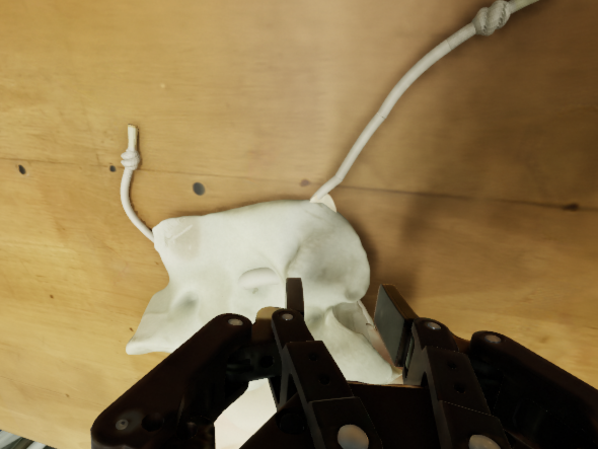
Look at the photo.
From the lens, the thin white rope at 484,18 is about 163 millimetres away.
The depth of point 561,192 is 187 millimetres.
Between point 360,278 and the thin white rope at 484,18, the distance is 137 millimetres.
Seen from the camera, point 288,423 lies at a depth of 75 millimetres.
The vector from point 10,360 to point 317,178 has a length of 469 millimetres.
